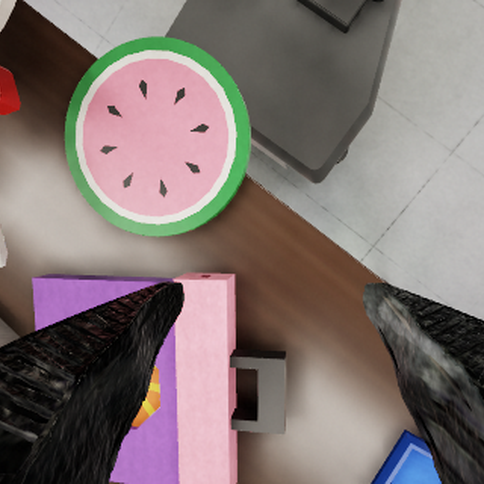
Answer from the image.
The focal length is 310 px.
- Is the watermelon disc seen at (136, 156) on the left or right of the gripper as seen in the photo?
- left
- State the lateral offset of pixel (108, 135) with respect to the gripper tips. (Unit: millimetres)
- 112 mm to the left
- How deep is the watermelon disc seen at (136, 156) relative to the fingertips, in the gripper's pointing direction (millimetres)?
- approx. 126 mm
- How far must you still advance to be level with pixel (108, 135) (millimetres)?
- approx. 133 mm
